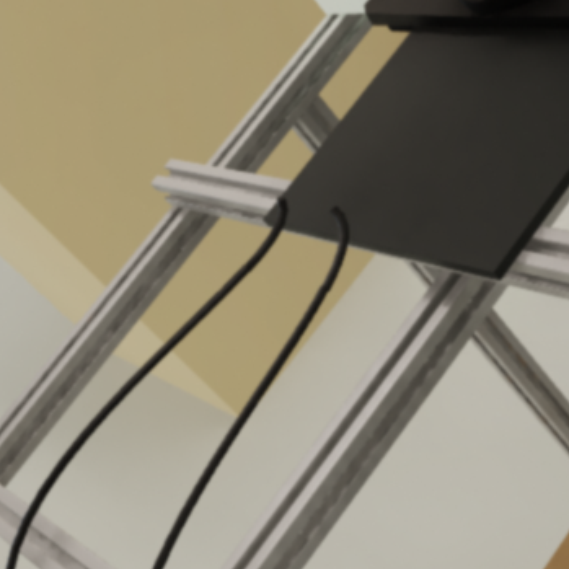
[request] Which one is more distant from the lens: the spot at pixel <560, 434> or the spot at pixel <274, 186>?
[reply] The spot at pixel <560, 434>.
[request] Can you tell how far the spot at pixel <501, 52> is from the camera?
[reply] 65.0 cm.
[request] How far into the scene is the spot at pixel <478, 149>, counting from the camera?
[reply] 61.1 cm.
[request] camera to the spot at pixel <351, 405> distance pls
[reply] 59.1 cm.
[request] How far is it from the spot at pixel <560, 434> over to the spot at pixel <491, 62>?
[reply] 43.0 cm.
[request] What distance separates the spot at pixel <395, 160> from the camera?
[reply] 64.5 cm.
